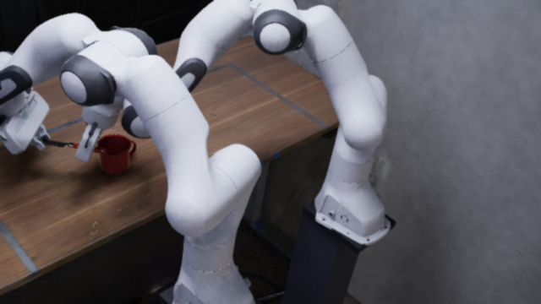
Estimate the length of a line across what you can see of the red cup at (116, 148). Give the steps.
Real size ≈ 11.4 cm
Endpoints: (116, 134), (116, 173)
Size in the image = 173 − 134 = 39 px
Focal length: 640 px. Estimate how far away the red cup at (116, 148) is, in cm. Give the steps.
Depth = focal length × real size / size in the image = 640 × 11.4 / 39 = 187.1 cm
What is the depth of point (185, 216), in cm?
121.0
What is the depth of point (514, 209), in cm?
200.1
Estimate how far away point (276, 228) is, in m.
2.926
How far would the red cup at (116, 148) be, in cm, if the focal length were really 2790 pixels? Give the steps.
Depth = focal length × real size / size in the image = 2790 × 11.4 / 39 = 815.5 cm
